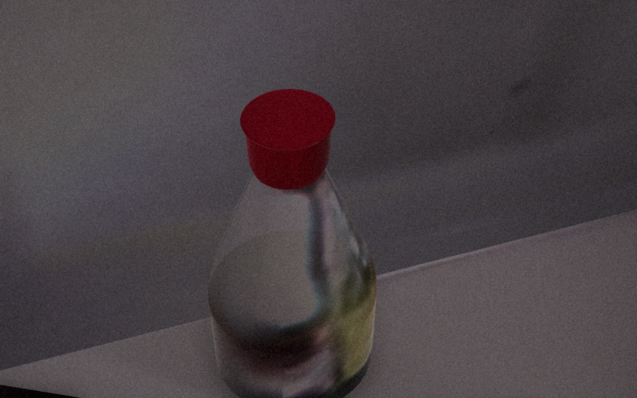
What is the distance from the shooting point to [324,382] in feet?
1.67

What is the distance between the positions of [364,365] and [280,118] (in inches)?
5.03

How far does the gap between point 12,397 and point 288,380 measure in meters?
0.12

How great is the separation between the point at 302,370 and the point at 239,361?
0.03 metres

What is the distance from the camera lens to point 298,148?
1.463 ft

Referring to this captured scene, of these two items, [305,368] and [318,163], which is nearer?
[318,163]

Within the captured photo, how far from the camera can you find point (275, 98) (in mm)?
465

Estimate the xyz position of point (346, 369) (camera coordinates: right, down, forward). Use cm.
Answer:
(1.2, 7.1, 51.3)

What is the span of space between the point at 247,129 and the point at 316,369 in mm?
110

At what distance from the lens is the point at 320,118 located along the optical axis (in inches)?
17.97

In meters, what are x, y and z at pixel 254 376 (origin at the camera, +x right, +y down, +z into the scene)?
(-0.026, 0.073, 0.508)

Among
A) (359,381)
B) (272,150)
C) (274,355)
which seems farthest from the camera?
(359,381)

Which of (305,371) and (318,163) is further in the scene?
(305,371)

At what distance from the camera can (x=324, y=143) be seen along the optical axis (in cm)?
45.5

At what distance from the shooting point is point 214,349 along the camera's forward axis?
0.53 m

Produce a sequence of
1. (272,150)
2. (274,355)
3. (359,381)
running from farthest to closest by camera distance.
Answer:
(359,381) > (274,355) > (272,150)

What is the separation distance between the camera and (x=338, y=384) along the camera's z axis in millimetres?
516

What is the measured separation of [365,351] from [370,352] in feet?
0.03

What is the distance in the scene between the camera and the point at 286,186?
0.46 metres

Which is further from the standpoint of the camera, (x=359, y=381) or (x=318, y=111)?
(x=359, y=381)

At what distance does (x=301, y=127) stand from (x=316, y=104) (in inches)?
0.58

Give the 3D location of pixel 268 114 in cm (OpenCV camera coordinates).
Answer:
(-1.9, -3.1, 45.8)

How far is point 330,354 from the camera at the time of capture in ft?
1.64
